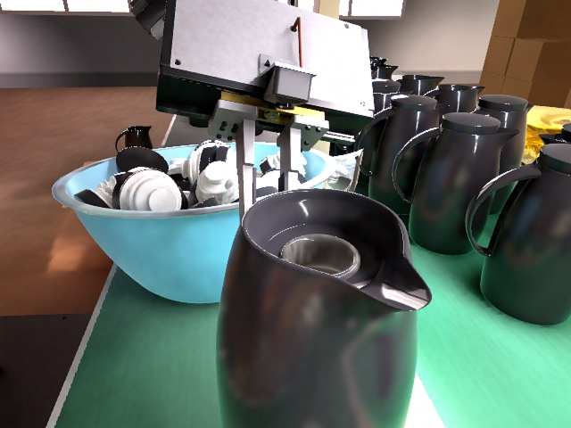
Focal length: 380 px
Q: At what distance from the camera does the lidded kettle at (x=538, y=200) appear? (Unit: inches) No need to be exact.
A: Approx. 17 inches
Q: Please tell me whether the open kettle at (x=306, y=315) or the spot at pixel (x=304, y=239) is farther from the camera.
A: The spot at pixel (x=304, y=239)
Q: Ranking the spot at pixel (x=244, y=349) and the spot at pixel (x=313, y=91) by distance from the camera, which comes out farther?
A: The spot at pixel (x=313, y=91)
